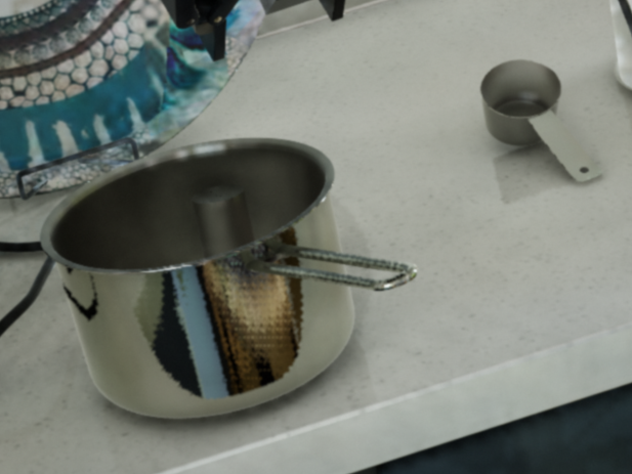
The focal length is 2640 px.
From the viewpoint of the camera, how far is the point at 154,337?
146.2 centimetres

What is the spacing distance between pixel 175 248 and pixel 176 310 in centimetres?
16.0

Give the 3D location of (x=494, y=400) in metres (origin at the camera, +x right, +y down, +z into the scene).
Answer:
(0.100, 0.092, 1.486)

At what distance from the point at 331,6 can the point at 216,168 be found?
12.0cm

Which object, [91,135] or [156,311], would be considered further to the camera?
[91,135]

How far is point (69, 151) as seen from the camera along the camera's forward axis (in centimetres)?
186.4

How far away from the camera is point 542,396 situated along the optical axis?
58.79 inches

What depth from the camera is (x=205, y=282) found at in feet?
4.74

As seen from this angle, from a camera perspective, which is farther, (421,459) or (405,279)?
(421,459)

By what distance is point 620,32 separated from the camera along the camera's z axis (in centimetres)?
177.2

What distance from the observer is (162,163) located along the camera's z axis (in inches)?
62.46

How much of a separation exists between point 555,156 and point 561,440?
23.9 centimetres

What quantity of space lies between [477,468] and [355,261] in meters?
0.19

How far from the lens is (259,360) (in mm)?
1470

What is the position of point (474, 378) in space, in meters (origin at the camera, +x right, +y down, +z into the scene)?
(0.089, 0.079, 1.478)

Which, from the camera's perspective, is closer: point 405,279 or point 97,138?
point 405,279

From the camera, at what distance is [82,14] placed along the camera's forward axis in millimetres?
1880
